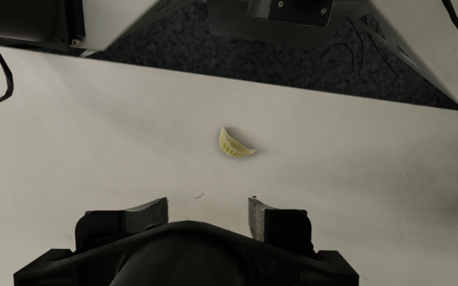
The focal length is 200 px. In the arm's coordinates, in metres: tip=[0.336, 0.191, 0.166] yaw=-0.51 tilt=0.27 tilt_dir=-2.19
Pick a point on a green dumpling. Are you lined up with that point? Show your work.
Green dumpling: pixel (225, 139)
Going straight down, the gripper lands at: (219, 155)
Offset right in the picture ≈ 0.011 m
Offset up in the picture ≈ 0.032 m
Picture right, in the arm's axes = (cos(yaw), sin(yaw)) = (cos(-0.51), sin(-0.51)) = (0.873, -0.488)
Picture up, in the arm's axes = (-sin(yaw), cos(yaw)) = (0.488, 0.873)
Move = offset right · picture right + offset up · picture up = 0.011 · (0.873, -0.488) + 0.032 · (0.488, 0.873) = (0.025, 0.023) m
New position = tip + move = (0.336, 0.191) + (0.025, 0.023) = (0.361, 0.214) m
Distance to move = √(0.025² + 0.023²) = 0.034 m
Lined up (within 0.02 m)? 0.034 ≥ 0.02, so no
